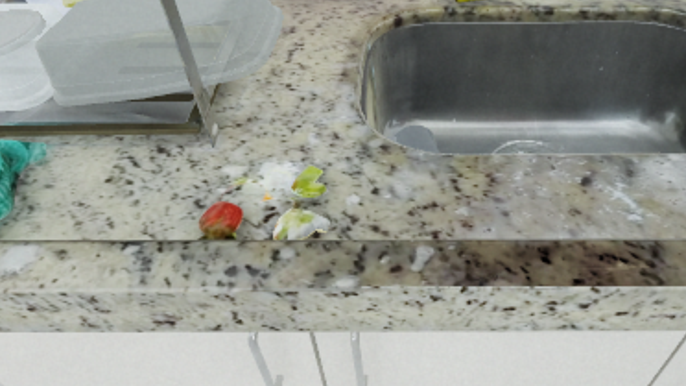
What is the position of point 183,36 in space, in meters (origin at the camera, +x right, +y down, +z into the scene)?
(-0.120, -0.121, 0.417)

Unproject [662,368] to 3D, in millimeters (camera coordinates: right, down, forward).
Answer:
(334, 183, 513)

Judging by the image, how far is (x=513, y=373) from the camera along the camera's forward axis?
0.537 metres

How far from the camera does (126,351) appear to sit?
0.550 metres

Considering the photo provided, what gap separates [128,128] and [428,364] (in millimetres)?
368

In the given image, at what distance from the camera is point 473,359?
0.519 meters

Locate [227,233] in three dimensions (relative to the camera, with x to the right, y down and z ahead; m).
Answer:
(-0.081, 0.029, 0.394)

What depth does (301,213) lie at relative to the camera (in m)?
0.404

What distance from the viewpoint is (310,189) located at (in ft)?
1.382

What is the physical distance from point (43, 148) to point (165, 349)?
21.8 centimetres

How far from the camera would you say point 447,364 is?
1.741 feet

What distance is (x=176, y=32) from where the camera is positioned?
0.404 meters

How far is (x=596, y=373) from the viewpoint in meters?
0.526

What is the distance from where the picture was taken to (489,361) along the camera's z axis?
0.519m
